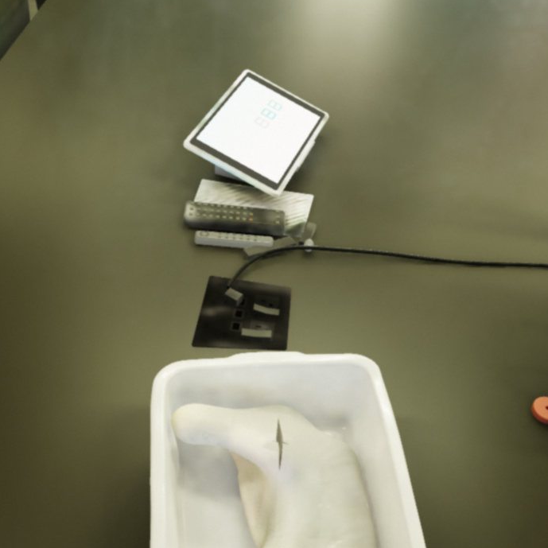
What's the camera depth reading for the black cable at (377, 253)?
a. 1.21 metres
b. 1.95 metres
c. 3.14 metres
a

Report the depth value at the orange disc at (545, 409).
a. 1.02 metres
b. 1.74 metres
a

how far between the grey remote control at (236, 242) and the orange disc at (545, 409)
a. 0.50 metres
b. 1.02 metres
a

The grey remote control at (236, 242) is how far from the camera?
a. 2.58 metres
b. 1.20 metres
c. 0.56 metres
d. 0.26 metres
b

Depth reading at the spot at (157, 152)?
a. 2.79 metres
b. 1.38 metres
b

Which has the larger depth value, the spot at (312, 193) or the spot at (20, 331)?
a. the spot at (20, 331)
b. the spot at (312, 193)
b

